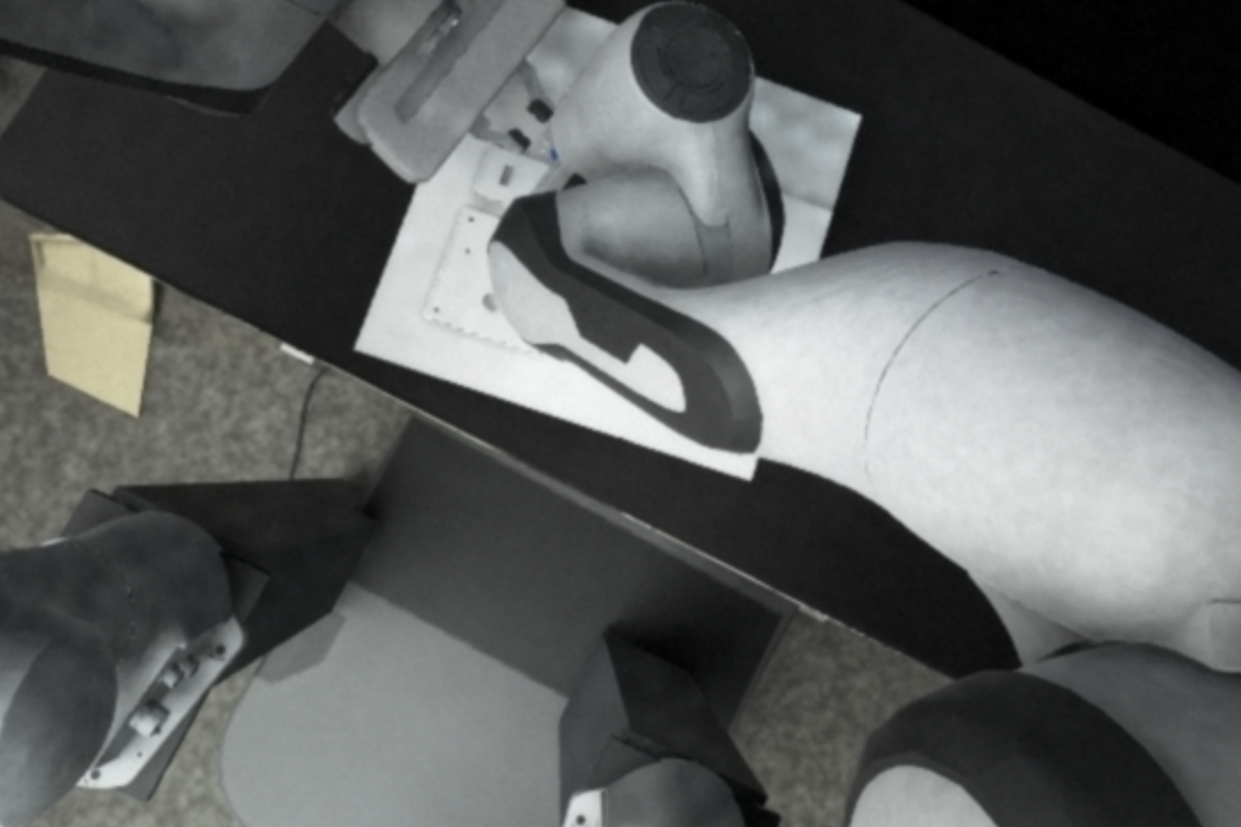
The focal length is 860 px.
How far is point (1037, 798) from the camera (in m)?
0.192
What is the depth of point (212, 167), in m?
0.791
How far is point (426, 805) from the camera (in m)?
1.208
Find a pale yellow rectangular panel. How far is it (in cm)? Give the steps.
Pixel: (103, 290)
Opposite edges: (41, 317), (152, 332)
Apparent size = sqrt((152 - 41)**2 + (332 - 317)**2) = 112 px
Real size ~ 18.5 cm
Distance from the camera = focal length * real size / apparent size = 860 * 18.5 / 112 = 142.1 cm
